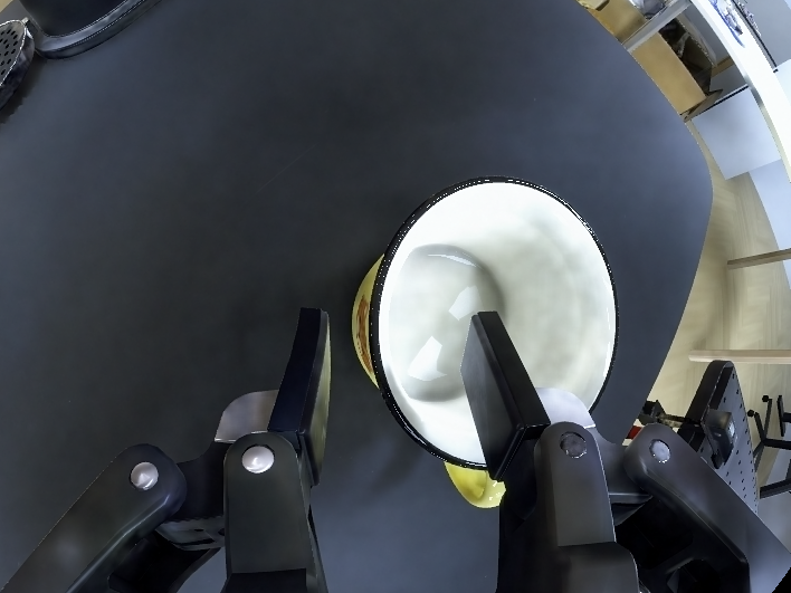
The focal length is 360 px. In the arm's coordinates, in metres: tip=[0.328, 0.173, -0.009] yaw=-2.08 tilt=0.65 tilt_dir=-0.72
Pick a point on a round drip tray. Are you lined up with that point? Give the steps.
Round drip tray: pixel (10, 74)
Spot straight below the gripper: (388, 337)
Gap right in the picture ~ -0.240 m
Gap up in the picture ~ 0.156 m
Picture right, in the arm's axes = (cos(yaw), sin(yaw)) = (cos(-2.08), sin(-2.08)) = (-0.487, -0.873)
Picture up, in the arm's axes = (-sin(yaw), cos(yaw)) = (0.873, -0.487)
Move = gap right * picture right + gap up * picture up = -0.240 * (-0.487, -0.873) + 0.156 * (0.873, -0.487) = (0.253, 0.134) m
Goal = tip + move = (0.328, 0.173) + (0.253, 0.134) = (0.581, 0.307) m
Length of the move = sqrt(0.253**2 + 0.134**2) = 0.286 m
Lined up (within 0.02 m)? 0.286 >= 0.02, so no
